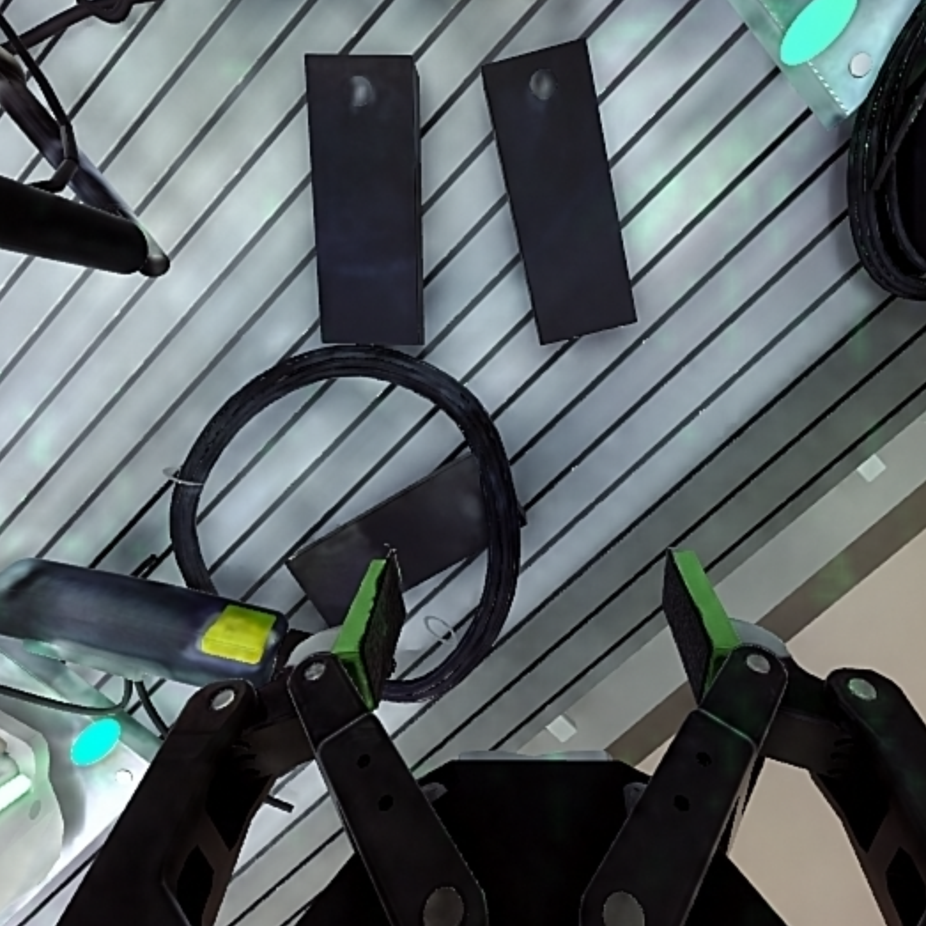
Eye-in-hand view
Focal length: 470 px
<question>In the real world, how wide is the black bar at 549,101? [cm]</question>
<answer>Approximately 6 centimetres</answer>
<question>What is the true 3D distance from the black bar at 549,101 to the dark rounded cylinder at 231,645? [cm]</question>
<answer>Approximately 36 centimetres</answer>
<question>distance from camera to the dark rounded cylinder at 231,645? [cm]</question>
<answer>Approximately 27 centimetres</answer>
